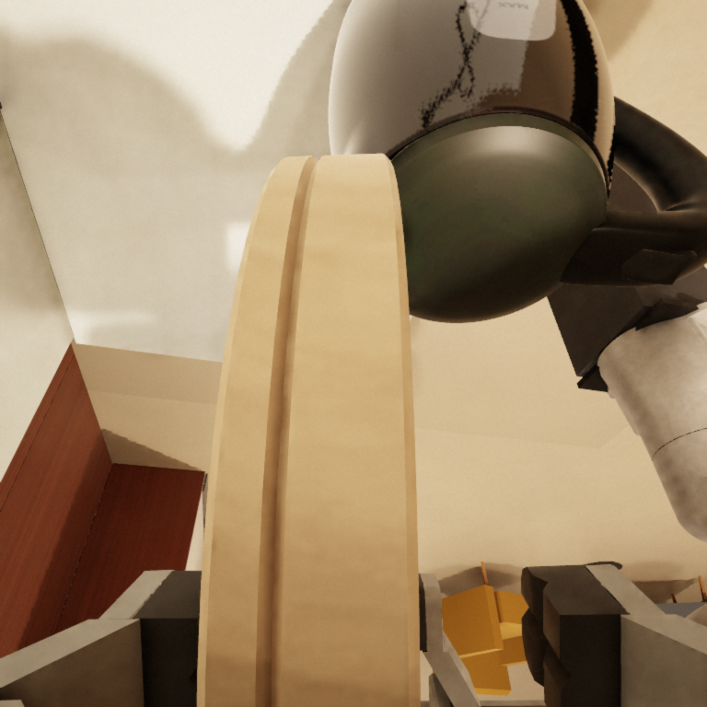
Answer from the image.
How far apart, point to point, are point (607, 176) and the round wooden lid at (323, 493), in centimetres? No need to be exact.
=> 21 cm
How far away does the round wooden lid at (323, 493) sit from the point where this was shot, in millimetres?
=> 41 mm
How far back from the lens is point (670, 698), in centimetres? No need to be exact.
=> 6 cm
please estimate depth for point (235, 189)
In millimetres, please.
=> 441 mm
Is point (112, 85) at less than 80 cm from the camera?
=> Yes
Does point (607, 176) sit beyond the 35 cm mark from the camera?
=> No
